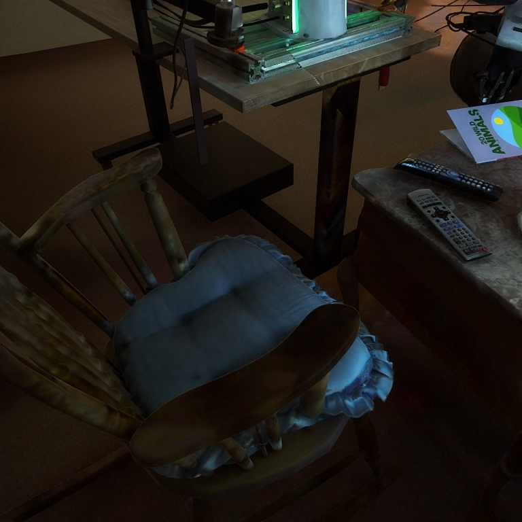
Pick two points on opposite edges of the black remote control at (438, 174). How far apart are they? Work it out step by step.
Actual size ≈ 20.4 cm
Endpoints: (399, 161), (501, 195)
Size in the image = √((501 - 399)² + (195 - 161)²) = 108 px
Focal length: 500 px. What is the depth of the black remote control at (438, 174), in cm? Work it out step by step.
Distance = focal length · actual size / size in the image = 500 · 20.4 / 108 = 94.4 cm
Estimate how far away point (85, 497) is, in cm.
112.9
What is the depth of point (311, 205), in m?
1.961
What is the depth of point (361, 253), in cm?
116.9
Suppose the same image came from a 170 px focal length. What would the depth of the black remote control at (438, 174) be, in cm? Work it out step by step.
Distance = focal length · actual size / size in the image = 170 · 20.4 / 108 = 32.1 cm
